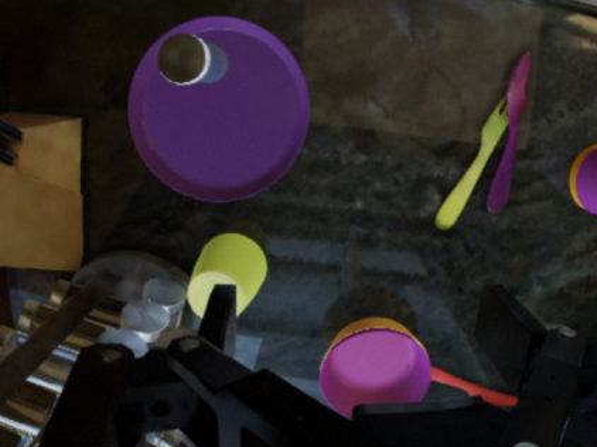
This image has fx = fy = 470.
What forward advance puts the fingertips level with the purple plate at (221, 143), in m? about 0.327 metres
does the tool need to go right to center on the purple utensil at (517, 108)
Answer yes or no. yes
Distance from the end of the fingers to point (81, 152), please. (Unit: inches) about 16.9 inches
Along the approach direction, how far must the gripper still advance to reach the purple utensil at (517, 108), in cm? about 28.2 centimetres
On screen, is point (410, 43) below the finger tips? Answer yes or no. no
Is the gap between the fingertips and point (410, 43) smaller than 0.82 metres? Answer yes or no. yes
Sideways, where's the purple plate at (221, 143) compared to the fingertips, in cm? 8.1 centimetres left
